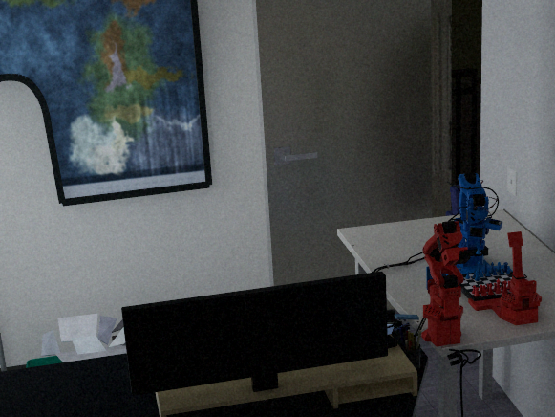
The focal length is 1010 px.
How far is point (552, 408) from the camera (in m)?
3.43
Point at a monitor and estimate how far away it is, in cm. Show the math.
Position in the image: (304, 328)
Edges: (127, 358), (386, 322)
Size in pixels = √((386 - 127)² + (358 - 322)²) = 261 px
Actual size ≈ 61.8 cm
Distance = focal length × actual size / size in pixels = 1010 × 61.8 / 261 = 239.1 cm
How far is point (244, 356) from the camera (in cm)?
236.5
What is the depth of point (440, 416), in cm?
283.0
